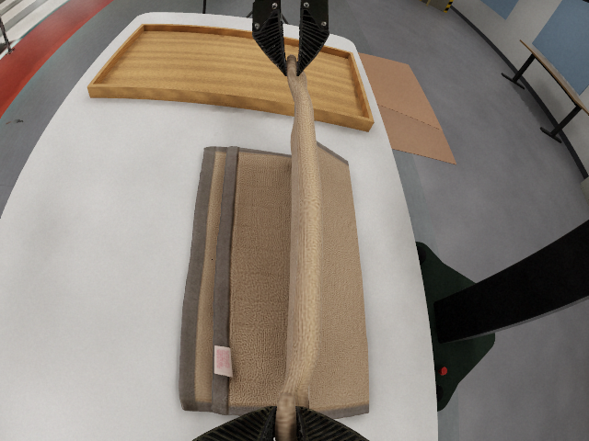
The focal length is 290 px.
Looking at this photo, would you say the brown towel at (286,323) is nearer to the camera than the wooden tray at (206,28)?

yes

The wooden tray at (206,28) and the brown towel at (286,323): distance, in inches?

24.0

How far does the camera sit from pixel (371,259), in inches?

14.1

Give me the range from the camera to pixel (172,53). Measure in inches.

18.5

